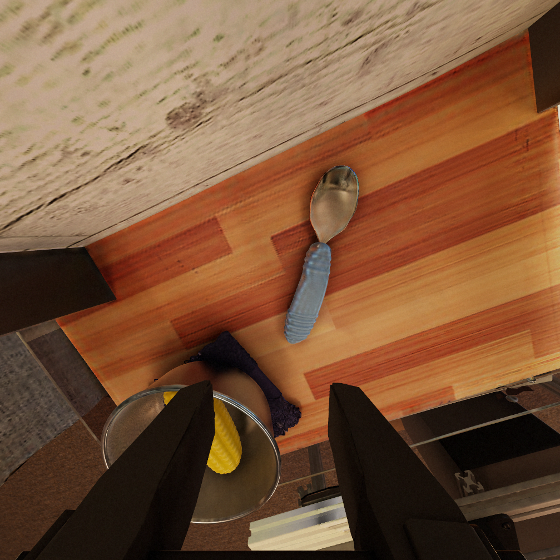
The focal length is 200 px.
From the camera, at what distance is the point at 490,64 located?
124mm

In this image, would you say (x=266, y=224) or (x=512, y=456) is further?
(x=512, y=456)

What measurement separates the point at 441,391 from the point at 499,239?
0.132m

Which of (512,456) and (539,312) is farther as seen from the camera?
(512,456)

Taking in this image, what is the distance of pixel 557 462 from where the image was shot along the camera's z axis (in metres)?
0.307

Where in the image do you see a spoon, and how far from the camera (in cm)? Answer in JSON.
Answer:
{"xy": [301, 315], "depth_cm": 14.7}

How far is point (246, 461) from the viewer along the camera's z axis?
0.168 metres

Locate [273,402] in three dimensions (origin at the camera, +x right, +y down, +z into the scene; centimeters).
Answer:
(-0.6, 10.5, 17.3)

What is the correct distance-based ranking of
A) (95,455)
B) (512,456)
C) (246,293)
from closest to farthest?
(246,293)
(512,456)
(95,455)

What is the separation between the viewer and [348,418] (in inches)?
2.41

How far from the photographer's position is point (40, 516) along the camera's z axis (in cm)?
98.1

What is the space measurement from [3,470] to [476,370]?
362 millimetres

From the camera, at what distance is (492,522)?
8.72 inches

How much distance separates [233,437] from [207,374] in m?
0.062

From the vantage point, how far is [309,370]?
175 mm

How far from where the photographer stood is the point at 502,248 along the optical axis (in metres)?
0.150

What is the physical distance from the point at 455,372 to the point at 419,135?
0.187 meters

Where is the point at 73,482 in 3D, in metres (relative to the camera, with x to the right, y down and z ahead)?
(-0.955, 0.936, 0.926)
